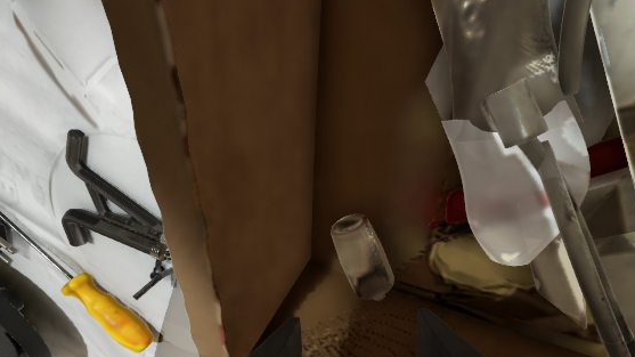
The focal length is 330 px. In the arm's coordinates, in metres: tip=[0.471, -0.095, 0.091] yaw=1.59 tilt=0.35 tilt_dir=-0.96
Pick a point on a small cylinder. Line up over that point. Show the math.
Small cylinder: pixel (363, 277)
Spot straight below the gripper: (391, 235)
Offset right in the image ≈ -0.006 m
Offset up in the image ≈ -0.009 m
Image right, in the arm's axes = (cos(yaw), sin(yaw)) = (cos(1.59), sin(1.59)) = (-0.019, 1.000)
Image up, in the arm's axes = (-sin(yaw), cos(yaw)) = (-1.000, -0.019)
Move = offset right × image right + offset up × image up = -0.006 × (-0.019, 1.000) + (-0.009) × (-1.000, -0.019) = (0.009, -0.006) m
Target = tip + move = (0.471, -0.095) + (0.009, -0.006) = (0.480, -0.101) m
Distance to move = √(0.009² + (-0.006)²) = 0.011 m
Already lined up (within 0.02 m)? 0.011 < 0.02, so yes
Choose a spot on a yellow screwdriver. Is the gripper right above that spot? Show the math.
Yellow screwdriver: pixel (84, 290)
Spot straight below the gripper: (391, 235)
Offset right in the image ≈ -0.212 m
Offset up in the image ≈ -0.090 m
Image right, in the arm's axes = (cos(yaw), sin(yaw)) = (cos(1.59), sin(1.59)) = (-0.019, 1.000)
Image up, in the arm's axes = (-sin(yaw), cos(yaw)) = (-1.000, -0.019)
Move = offset right × image right + offset up × image up = -0.212 × (-0.019, 1.000) + (-0.090) × (-1.000, -0.019) = (0.094, -0.210) m
Target = tip + move = (0.471, -0.095) + (0.094, -0.210) = (0.565, -0.305) m
Distance to move = √(0.094² + (-0.210)²) = 0.230 m
Lined up (within 0.02 m)? 0.230 ≥ 0.02, so no
